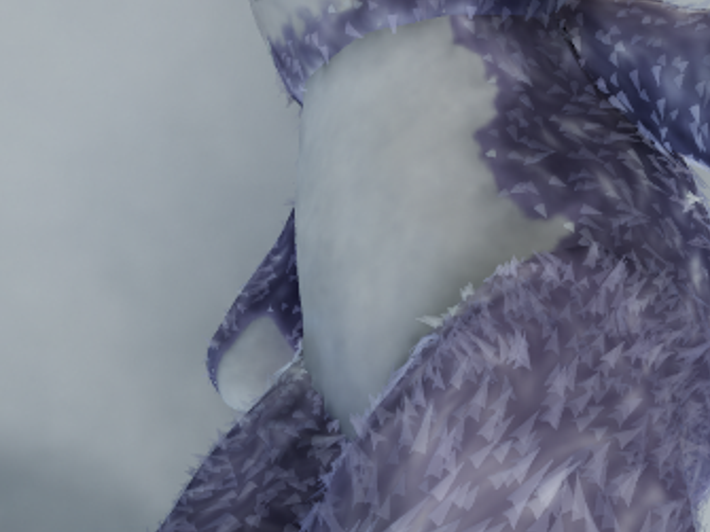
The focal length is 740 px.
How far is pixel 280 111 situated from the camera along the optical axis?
0.970ft

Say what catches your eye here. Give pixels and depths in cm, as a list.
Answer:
- purple bunny doll (522, 153): 14.2 cm

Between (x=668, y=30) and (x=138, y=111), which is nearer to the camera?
(x=668, y=30)

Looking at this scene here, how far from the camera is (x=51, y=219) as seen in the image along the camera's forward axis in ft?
1.011

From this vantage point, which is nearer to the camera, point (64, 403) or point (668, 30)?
point (668, 30)

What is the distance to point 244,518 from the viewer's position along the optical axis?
0.465 feet

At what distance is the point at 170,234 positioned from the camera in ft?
0.986

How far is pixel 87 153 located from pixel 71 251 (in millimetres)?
38

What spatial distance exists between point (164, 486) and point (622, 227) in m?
0.221

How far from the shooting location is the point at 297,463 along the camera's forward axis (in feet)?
0.485

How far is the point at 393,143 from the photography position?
151mm

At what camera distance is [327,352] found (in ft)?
0.504

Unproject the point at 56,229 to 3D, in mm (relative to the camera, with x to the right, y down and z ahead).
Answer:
(-112, -13, 308)

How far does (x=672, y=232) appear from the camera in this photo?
0.143m

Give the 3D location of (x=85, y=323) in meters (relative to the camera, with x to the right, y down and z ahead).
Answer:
(-0.101, 0.022, 0.304)

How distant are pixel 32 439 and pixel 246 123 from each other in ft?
0.481

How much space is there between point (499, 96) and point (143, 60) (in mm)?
197
